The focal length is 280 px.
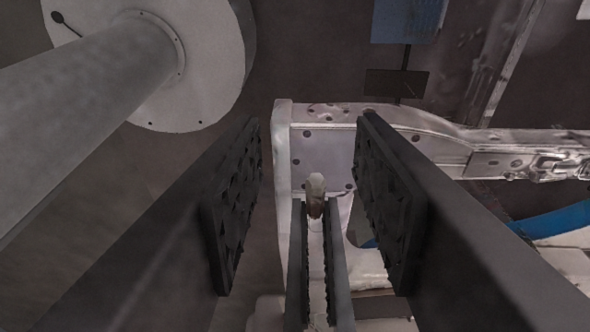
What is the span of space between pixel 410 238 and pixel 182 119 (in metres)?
0.902

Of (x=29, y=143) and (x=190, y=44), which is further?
(x=190, y=44)

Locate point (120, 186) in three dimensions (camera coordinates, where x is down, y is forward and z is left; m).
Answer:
(0.107, 1.420, 0.898)

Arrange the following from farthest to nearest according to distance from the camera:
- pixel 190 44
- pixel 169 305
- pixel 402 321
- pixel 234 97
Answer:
pixel 234 97
pixel 190 44
pixel 402 321
pixel 169 305

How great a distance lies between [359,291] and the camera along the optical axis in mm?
424

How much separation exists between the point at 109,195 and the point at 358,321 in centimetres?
147.4

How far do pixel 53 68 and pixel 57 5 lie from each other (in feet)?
1.372

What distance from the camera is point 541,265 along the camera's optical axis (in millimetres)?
30

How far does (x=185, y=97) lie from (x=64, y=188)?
1.128 meters

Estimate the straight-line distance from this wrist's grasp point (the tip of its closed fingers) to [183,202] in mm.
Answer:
57

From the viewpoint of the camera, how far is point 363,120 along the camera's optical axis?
3.29 inches

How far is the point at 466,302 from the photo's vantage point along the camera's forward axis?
0.109ft

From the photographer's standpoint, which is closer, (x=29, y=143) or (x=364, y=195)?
(x=364, y=195)

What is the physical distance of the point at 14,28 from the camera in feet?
3.157

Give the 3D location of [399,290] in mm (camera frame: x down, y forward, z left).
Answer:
(23, 51, -19)

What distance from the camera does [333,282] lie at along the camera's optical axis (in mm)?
110

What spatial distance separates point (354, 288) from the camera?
430 mm

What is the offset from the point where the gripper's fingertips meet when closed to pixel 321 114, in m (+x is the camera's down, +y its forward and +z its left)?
(-0.046, 0.189, -0.023)

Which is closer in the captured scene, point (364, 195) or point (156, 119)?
point (364, 195)

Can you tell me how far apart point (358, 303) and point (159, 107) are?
2.476 feet

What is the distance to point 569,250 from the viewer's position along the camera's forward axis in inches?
16.31

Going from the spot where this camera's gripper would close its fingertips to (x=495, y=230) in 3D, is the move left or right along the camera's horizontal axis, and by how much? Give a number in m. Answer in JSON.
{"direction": "right", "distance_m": 0.021}

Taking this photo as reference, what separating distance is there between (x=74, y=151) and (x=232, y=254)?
1.529 feet

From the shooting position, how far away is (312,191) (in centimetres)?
10.9

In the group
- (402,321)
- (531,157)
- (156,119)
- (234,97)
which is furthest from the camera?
(156,119)

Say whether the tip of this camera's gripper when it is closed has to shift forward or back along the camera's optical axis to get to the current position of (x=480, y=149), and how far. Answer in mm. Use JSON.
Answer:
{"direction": "forward", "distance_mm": 175}

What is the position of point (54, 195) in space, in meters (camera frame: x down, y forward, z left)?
(0.147, 1.351, 1.175)
